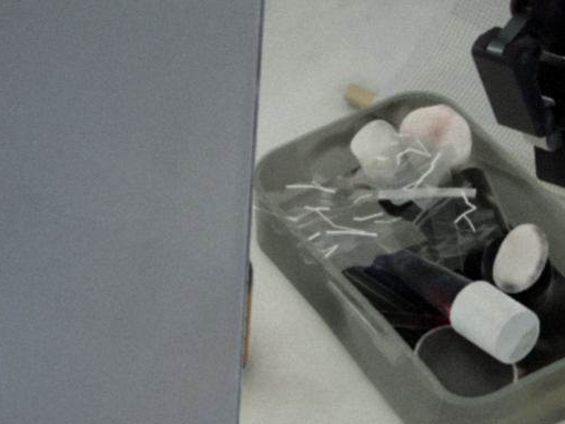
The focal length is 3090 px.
To grasp the powder puff at 514,265, the gripper must open about 0.03 m.
Taking depth into account, the clear wrapper at 416,174 and the cosmetic container at 491,331 are 0.14 m apart.
